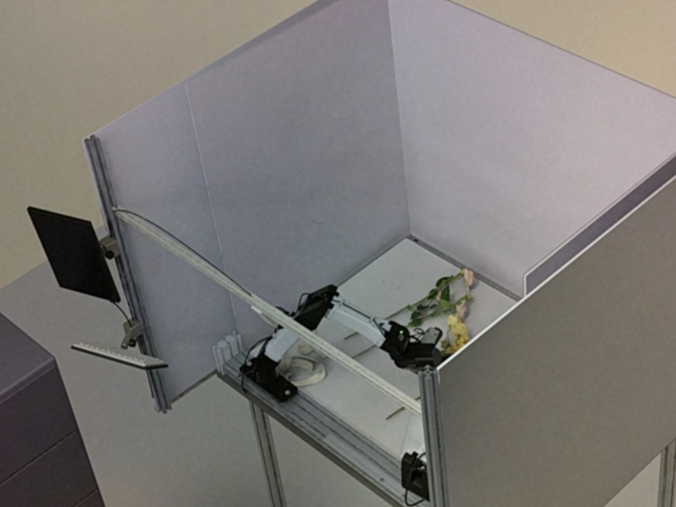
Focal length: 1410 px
I'd like the distance from the camera to the pale pink flowers at pixel <445, 293>. (Unit: feet)

about 14 feet

From the viewpoint of this shot, is the single pale pink rose at pixel <466, 275> under 6.9 feet away?

no

Estimate the real-world distance between the pale pink flowers at pixel <445, 293> and point <671, 130>. (Unit: feet)

about 4 feet

Depth reading at the keyboard at pixel <141, 359> in feet?

about 13 feet

Depth check: is point <34, 443> in front of point <656, 219> from the camera's point of view?

no

What is the Euclidean distance between the single pale pink rose at pixel <466, 275> and the keyboard at pixel <141, 359> in feet?

about 4 feet

How far does the camera sit from point <536, 128> in feet?

about 13 feet

